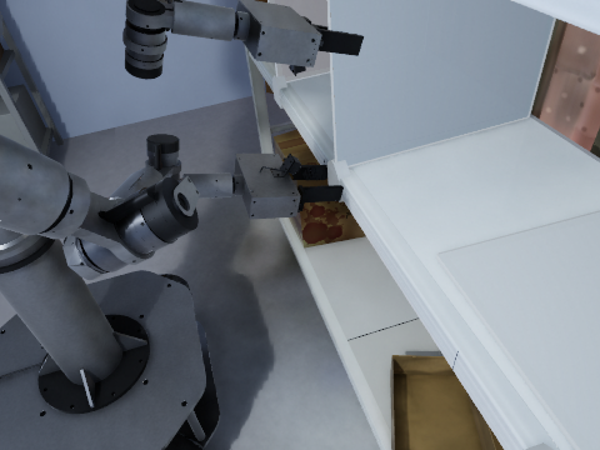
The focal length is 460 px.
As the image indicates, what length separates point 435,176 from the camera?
0.80m

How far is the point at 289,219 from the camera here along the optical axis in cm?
165.9

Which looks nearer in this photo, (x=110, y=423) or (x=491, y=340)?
(x=491, y=340)

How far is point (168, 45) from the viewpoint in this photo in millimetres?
2377

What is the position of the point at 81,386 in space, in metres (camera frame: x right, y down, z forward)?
(-0.475, 0.352, 0.972)

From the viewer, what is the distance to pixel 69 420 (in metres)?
0.93

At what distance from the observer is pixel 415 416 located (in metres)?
1.09

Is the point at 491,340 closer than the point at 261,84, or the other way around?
the point at 491,340

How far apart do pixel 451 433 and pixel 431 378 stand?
13.8 cm

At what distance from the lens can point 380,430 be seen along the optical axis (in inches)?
42.26

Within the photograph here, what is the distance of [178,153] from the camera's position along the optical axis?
2.349 ft

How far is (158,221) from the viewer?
1.413ft

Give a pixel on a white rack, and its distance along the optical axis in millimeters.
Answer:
(355, 289), 1393 millimeters

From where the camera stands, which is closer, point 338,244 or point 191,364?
point 191,364

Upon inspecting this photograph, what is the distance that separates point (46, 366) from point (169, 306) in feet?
0.97

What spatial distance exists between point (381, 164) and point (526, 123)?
0.31m

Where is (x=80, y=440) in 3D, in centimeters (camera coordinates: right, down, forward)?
(-44.0, 43.2, 89.4)

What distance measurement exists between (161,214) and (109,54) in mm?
2245
